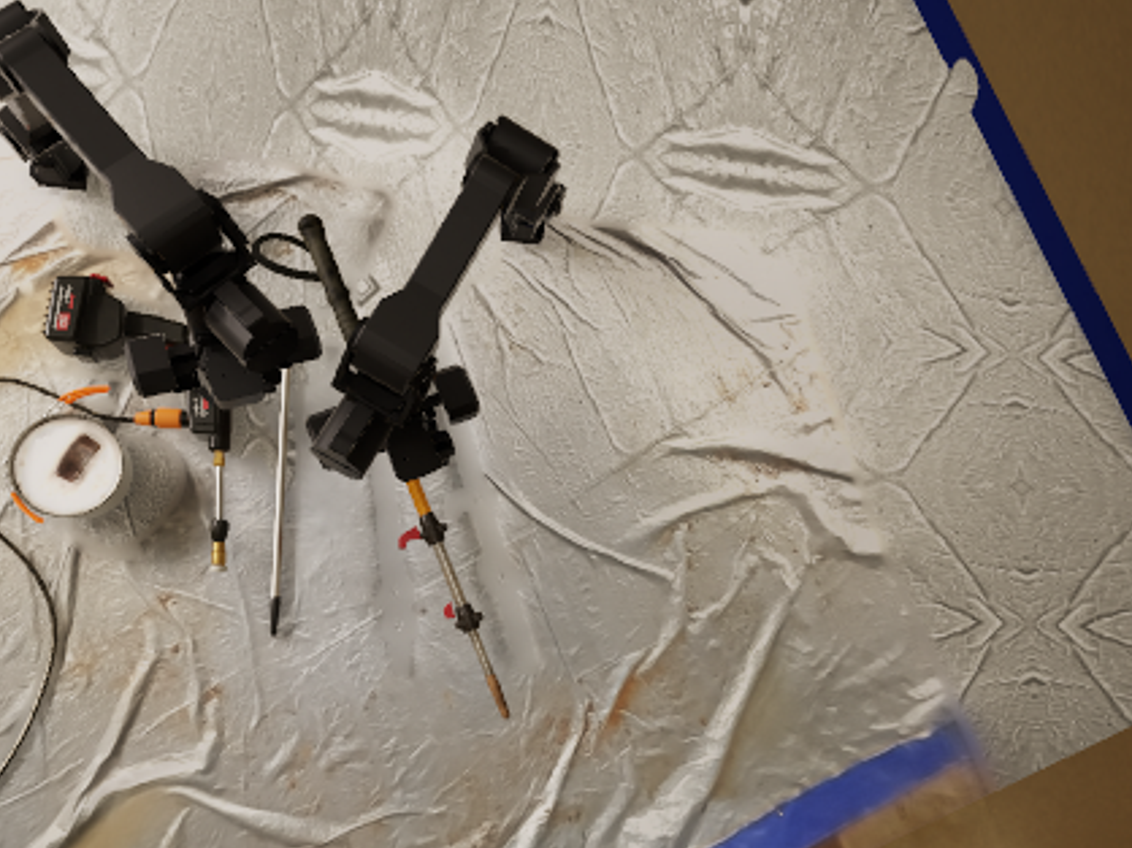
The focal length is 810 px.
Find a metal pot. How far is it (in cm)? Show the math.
Position in the image: (44, 451)
Edge pixels: (48, 410), (84, 519)
Apparent size = sqrt((84 - 48)**2 + (519 - 410)**2) = 115 px
Real size ~ 14.0 cm
Depth = focal length * real size / apparent size = 810 * 14.0 / 115 = 98.6 cm
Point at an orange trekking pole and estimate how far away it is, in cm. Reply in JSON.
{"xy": [426, 524], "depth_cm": 96.4}
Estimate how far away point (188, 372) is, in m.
0.818
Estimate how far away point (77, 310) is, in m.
1.000
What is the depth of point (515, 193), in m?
0.749
